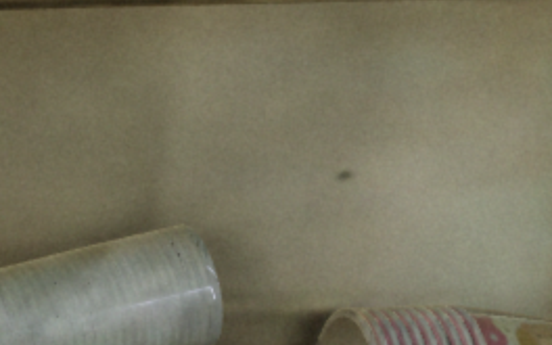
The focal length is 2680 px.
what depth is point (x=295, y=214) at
1115 millimeters

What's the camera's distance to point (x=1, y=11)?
1045 millimeters

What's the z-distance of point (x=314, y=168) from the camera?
1106 millimeters

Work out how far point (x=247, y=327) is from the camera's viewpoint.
1136 millimeters

